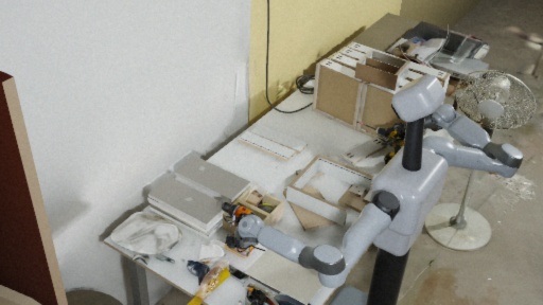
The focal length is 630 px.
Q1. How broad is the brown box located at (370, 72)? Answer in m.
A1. 0.26

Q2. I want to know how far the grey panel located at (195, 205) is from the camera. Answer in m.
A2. 2.71

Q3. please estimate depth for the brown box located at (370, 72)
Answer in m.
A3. 3.16

